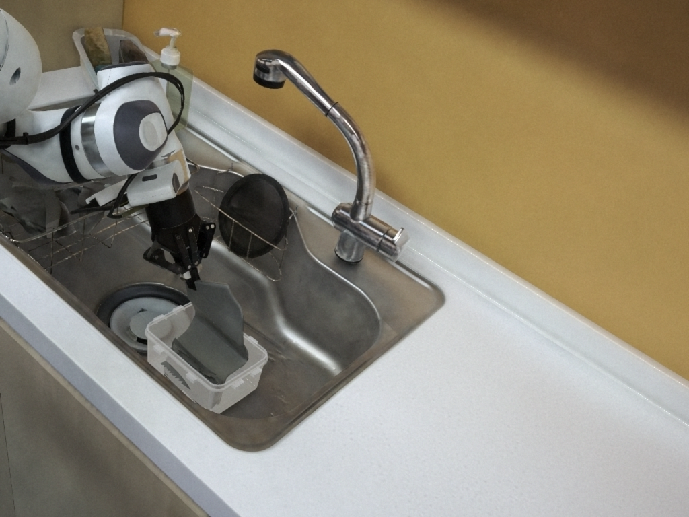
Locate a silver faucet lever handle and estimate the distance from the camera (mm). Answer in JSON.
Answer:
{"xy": [389, 242], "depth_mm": 1114}

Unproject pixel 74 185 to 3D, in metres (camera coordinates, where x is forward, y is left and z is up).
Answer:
(1.429, 0.565, 0.153)

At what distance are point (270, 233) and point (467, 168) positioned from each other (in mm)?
385

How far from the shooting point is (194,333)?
113.2 centimetres

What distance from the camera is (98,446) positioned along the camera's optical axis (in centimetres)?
93.8

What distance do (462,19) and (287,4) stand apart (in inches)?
13.84

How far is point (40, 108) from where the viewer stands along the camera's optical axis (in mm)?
1322

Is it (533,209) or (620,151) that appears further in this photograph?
(533,209)

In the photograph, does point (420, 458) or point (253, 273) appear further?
point (253, 273)

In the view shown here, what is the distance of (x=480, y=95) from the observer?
1.07 m

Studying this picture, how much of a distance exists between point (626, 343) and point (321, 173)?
2.028ft

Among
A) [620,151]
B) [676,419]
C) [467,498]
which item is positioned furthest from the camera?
[676,419]

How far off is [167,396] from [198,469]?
11.2cm

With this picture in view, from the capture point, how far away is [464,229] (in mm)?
1180

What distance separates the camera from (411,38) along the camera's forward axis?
3.641 feet

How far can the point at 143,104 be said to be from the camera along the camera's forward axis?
0.90 m

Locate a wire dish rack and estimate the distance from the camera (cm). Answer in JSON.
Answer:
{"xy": [52, 231], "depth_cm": 106.7}

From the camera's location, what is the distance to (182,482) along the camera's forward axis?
80.1cm

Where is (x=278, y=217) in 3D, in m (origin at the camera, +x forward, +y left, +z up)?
(1.273, 0.122, 0.076)
